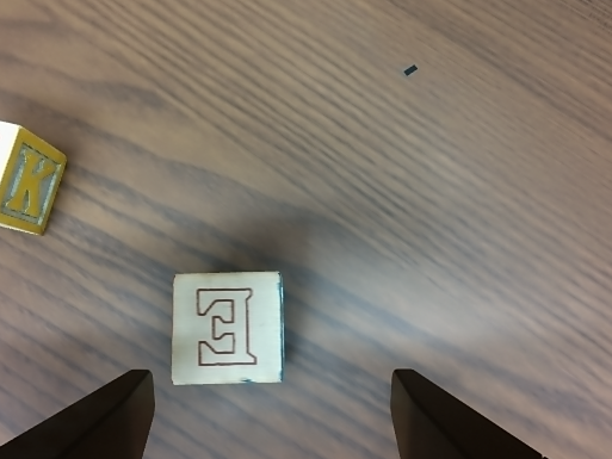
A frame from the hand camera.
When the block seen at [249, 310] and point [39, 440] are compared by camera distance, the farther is the block seen at [249, 310].
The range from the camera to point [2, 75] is 16.4 cm.
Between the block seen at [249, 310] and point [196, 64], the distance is 9.8 cm.
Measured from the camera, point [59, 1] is 17.0 cm away.
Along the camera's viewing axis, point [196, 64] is 16.7 cm out.
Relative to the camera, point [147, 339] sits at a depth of 15.0 cm.
